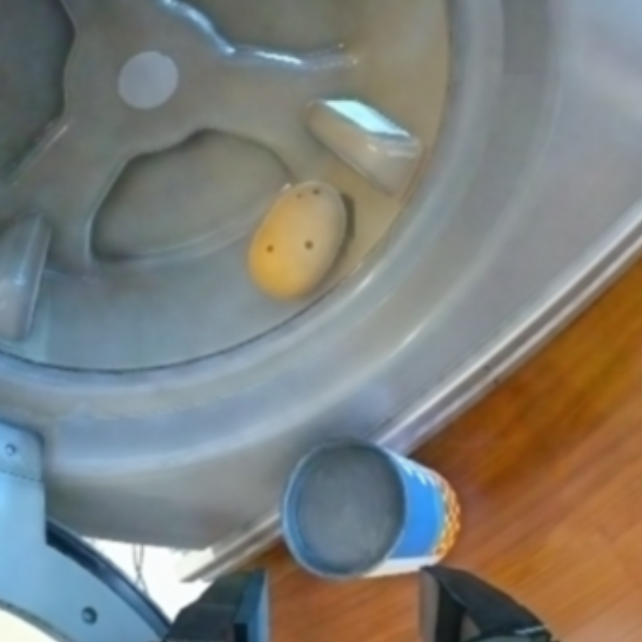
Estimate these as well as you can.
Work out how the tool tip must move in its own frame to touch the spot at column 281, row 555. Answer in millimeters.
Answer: left 33 mm; down 47 mm; forward 167 mm
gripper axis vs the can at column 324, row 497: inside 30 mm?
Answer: yes
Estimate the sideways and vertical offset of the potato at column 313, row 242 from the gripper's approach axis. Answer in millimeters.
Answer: left 10 mm; up 132 mm
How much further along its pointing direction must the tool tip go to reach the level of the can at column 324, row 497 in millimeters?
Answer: about 79 mm
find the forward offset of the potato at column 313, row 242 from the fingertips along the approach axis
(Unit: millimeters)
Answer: about 53 mm
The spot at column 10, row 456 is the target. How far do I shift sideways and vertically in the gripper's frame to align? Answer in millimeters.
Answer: left 131 mm; up 38 mm
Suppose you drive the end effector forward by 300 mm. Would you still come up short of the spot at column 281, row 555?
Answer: no
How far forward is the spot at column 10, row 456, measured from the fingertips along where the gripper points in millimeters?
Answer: about 16 mm
